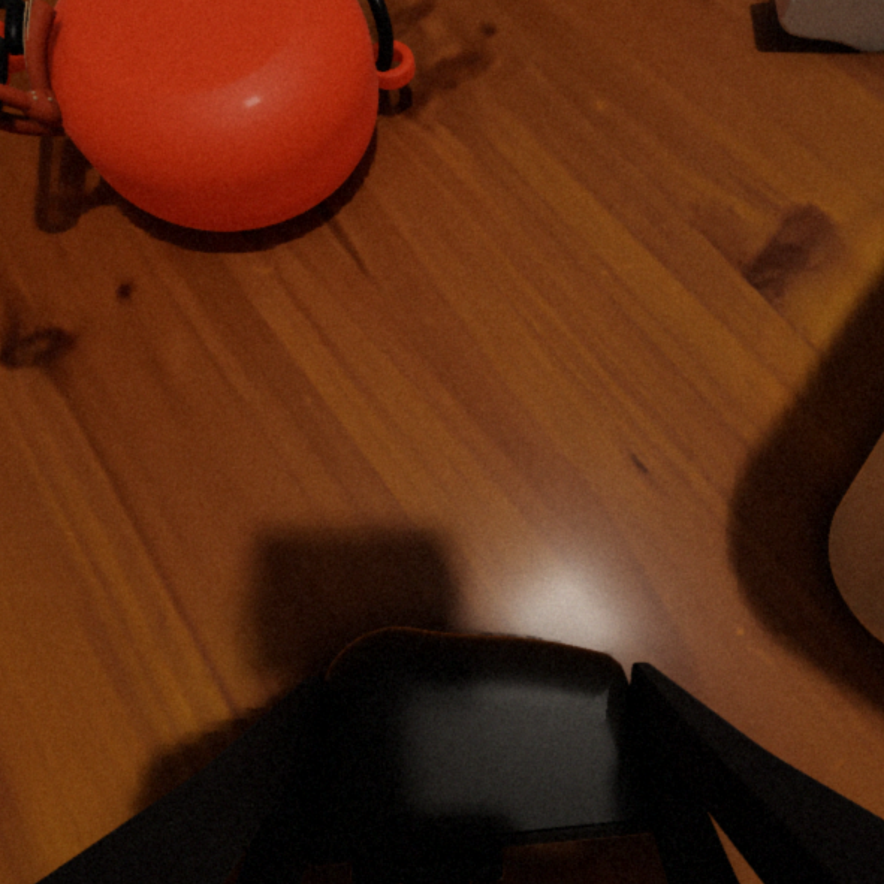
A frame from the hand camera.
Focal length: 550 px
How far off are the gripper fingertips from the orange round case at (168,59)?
15.0cm.
